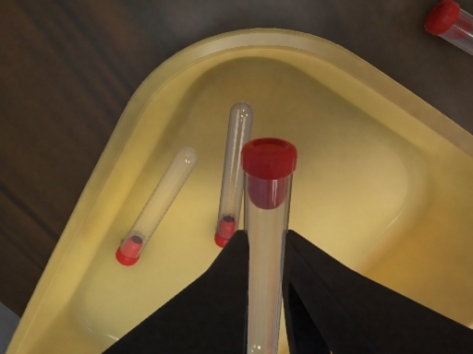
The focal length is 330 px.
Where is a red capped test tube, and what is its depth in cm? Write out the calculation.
Location: (132, 241)
Endpoints: (150, 197), (168, 208)
Apparent size = sqrt((168 - 150)^2 + (208 - 197)^2) = 21 px
Real size: about 1.1 cm
Depth = focal length * real size / apparent size = 330 * 1.1 / 21 = 17.3 cm
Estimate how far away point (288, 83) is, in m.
0.16
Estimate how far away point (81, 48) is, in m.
0.16
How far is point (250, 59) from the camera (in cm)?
15.1
